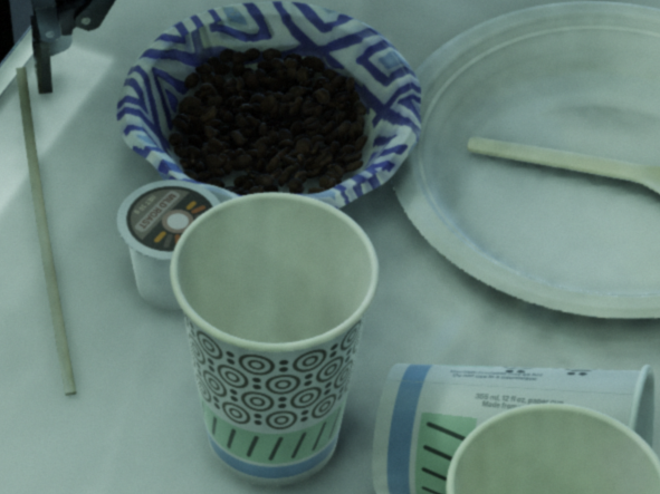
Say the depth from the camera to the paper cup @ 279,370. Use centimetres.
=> 101.4 cm
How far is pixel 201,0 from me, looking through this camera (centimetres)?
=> 130.9 cm
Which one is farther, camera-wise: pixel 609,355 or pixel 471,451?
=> Pixel 609,355
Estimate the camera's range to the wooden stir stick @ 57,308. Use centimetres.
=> 115.7 cm
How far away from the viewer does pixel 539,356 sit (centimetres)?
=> 114.6 cm
